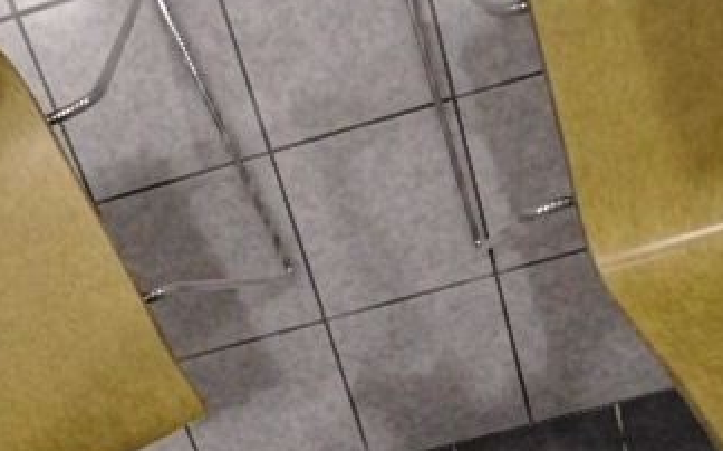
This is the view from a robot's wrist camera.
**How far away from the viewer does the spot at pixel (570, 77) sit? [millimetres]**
537

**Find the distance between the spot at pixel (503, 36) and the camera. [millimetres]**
959

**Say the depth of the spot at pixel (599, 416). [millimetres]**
1125

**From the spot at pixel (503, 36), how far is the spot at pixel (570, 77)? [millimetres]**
452

